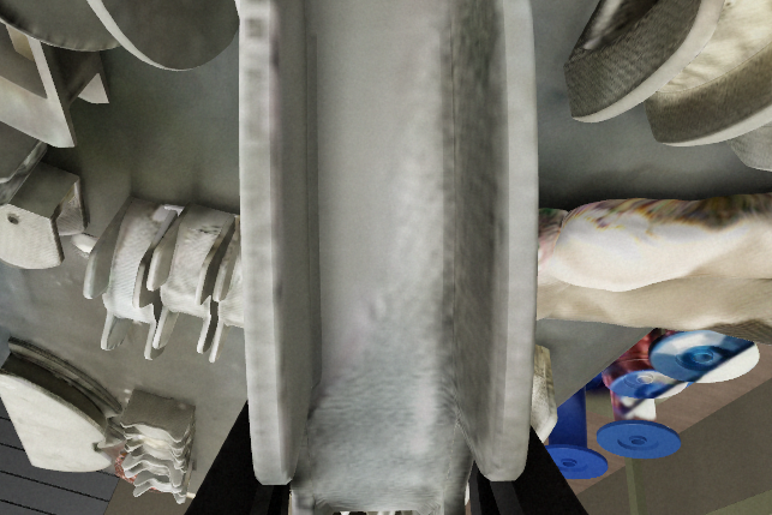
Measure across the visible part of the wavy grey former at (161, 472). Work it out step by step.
Physical size: about 6.2 cm
Edge pixels: (123, 460), (184, 480)
Size in pixels = sqrt((184 - 123)^2 + (480 - 460)^2) = 64 px
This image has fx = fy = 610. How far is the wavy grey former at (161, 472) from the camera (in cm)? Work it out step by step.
Distance from the camera = focal length * physical size / size in pixels = 610 * 6.2 / 64 = 59.1 cm
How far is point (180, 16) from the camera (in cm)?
18.0
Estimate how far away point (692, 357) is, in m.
1.327
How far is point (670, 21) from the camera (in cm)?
15.5
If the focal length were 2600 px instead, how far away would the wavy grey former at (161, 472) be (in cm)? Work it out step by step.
Distance from the camera = focal length * physical size / size in pixels = 2600 * 6.2 / 64 = 251.9 cm
